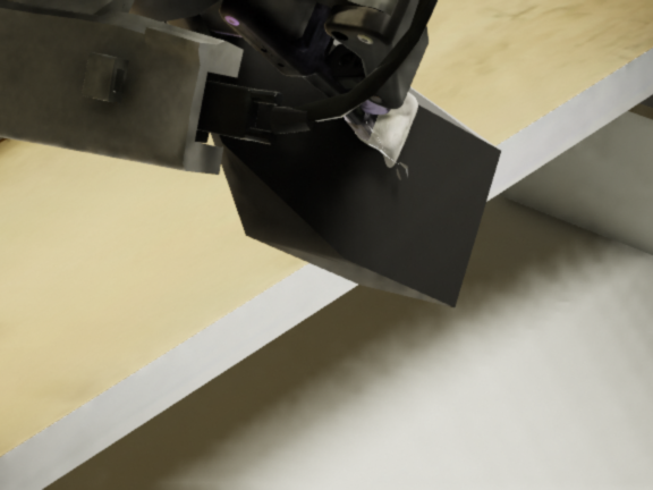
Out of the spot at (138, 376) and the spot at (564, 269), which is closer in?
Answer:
The spot at (138, 376).
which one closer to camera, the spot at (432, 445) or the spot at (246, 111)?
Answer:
The spot at (246, 111).
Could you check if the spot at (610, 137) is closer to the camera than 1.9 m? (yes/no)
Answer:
Yes.
